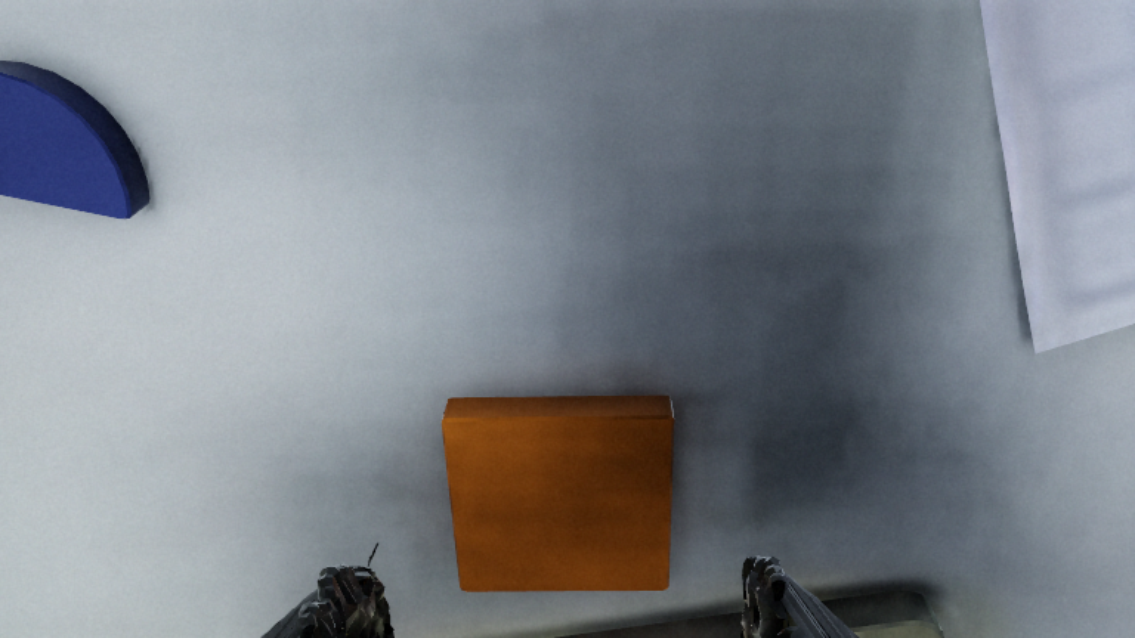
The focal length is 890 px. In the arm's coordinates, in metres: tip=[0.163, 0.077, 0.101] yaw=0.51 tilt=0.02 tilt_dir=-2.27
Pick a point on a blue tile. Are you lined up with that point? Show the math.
Blue tile: at (80, 172)
Spot straight below the gripper: (562, 545)
Offset right in the image ~ -0.046 m
Offset up in the image ~ 0.046 m
Image right, in the arm's axes = (cos(yaw), sin(yaw)) = (cos(0.51), sin(0.51)) = (0.873, 0.488)
Image up, in the arm's axes = (-sin(yaw), cos(yaw)) = (-0.488, 0.873)
Move = offset right * image right + offset up * image up = -0.046 * (0.873, 0.488) + 0.046 * (-0.488, 0.873) = (-0.063, 0.018) m
Goal = tip + move = (0.163, 0.077) + (-0.063, 0.018) = (0.100, 0.095) m
Distance to move = sqrt((-0.063)**2 + 0.018**2) = 0.066 m
Lined up (within 0.02 m)? 0.066 >= 0.02, so no
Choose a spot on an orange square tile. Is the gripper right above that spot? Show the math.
Orange square tile: at (520, 470)
Spot straight below the gripper: (562, 545)
Offset right in the image ~ -0.004 m
Offset up in the image ~ 0.011 m
Image right, in the arm's axes = (cos(yaw), sin(yaw)) = (cos(0.51), sin(0.51)) = (0.873, 0.488)
Image up, in the arm's axes = (-sin(yaw), cos(yaw)) = (-0.488, 0.873)
Move = offset right * image right + offset up * image up = -0.004 * (0.873, 0.488) + 0.011 * (-0.488, 0.873) = (-0.009, 0.008) m
Goal = tip + move = (0.163, 0.077) + (-0.009, 0.008) = (0.154, 0.085) m
Distance to move = sqrt((-0.009)**2 + 0.008**2) = 0.012 m
Lined up (within 0.02 m)? 0.012 < 0.02, so yes
